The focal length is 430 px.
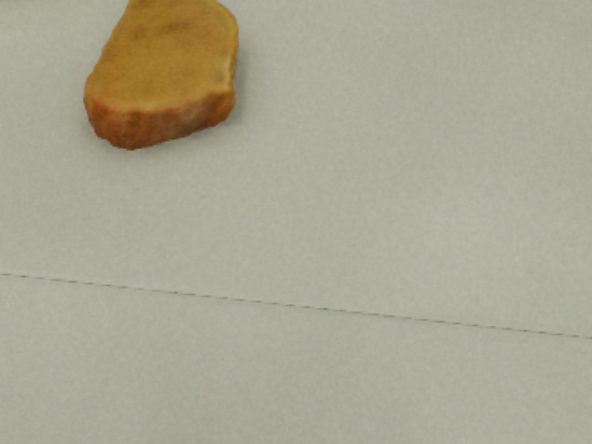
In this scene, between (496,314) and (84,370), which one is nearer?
(84,370)

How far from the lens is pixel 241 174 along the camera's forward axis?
0.768 ft

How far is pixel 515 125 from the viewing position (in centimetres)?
29.5

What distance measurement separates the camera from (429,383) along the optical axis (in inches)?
7.32

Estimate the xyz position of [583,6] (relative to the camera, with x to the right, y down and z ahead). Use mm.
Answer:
(190, -143, 387)

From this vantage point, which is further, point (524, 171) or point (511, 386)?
point (524, 171)

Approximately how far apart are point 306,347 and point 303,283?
31mm

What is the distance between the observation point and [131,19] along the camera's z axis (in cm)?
26.2

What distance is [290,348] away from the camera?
7.12 inches

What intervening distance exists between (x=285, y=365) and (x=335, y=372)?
2.1 cm

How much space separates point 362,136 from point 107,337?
0.18 metres

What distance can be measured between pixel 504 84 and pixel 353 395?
22.9 centimetres

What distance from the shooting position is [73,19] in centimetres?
28.9

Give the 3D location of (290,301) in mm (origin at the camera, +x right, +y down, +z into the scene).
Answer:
(-4, 37, 195)

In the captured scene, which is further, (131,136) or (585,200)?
(585,200)

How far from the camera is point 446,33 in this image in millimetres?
342

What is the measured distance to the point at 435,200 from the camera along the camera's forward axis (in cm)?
24.9
